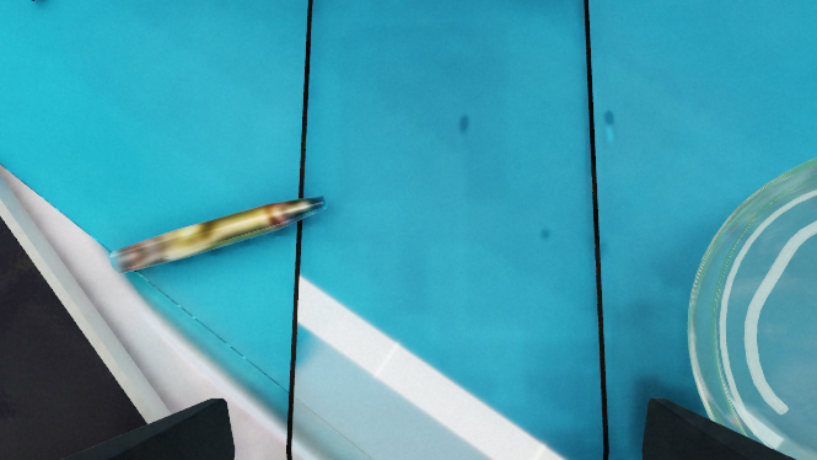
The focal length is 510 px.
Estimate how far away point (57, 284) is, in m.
0.114
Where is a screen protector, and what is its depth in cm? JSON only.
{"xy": [387, 378], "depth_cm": 11.6}
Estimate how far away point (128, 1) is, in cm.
13.3
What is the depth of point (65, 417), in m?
0.109
